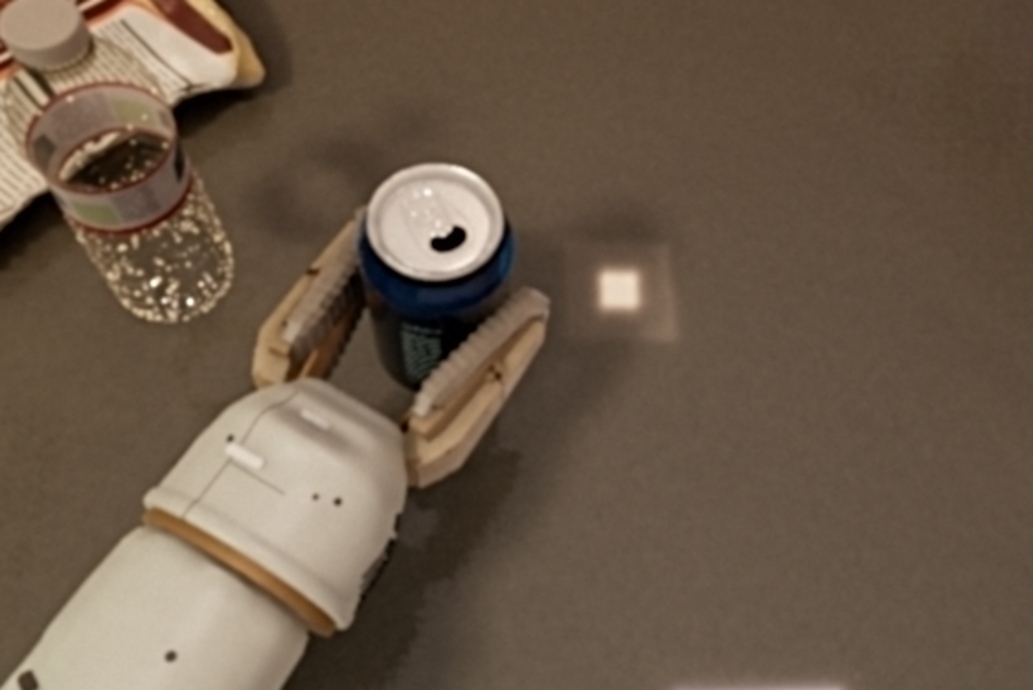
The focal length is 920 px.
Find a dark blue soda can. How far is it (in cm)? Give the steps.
Position in the image: (427, 310)
Edges: (364, 289), (512, 262)
Size in pixels = √((512 − 364)² + (289 − 262)²) = 150 px
Real size ≈ 6.4 cm
Distance from the camera = focal length × real size ÷ size in pixels = 920 × 6.4 ÷ 150 = 39.3 cm
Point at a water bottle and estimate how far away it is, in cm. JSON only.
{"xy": [113, 122], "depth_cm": 37.6}
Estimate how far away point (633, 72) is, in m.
0.65
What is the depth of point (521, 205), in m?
0.58
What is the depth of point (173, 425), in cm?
49.1
